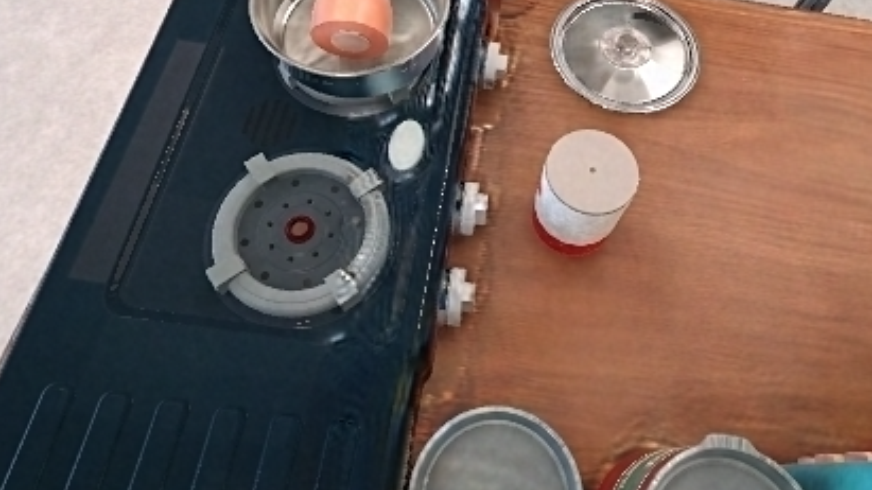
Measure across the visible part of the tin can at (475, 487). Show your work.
True span ≈ 6.6 cm
Edge pixels: (409, 487), (581, 487)
Apparent span = 581 − 409 = 172 px
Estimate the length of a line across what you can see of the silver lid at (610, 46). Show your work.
True span ≈ 9.8 cm
Edge pixels: (553, 27), (697, 75)
Apparent span = √((697 − 553)² + (75 − 27)²) = 152 px
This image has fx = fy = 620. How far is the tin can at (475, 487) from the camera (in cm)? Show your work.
Distance = focal length × true span ÷ apparent span = 620 × 6.6 ÷ 172 = 23.8 cm
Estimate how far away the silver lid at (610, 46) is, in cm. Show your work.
Distance = focal length × true span ÷ apparent span = 620 × 9.8 ÷ 152 = 40.0 cm
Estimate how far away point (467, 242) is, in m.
0.34
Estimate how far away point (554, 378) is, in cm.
30.8
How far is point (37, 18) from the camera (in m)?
1.22
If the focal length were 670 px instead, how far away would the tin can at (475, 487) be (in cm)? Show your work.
Distance = focal length × true span ÷ apparent span = 670 × 6.6 ÷ 172 = 25.7 cm
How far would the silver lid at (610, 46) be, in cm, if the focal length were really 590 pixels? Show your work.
Distance = focal length × true span ÷ apparent span = 590 × 9.8 ÷ 152 = 38.0 cm
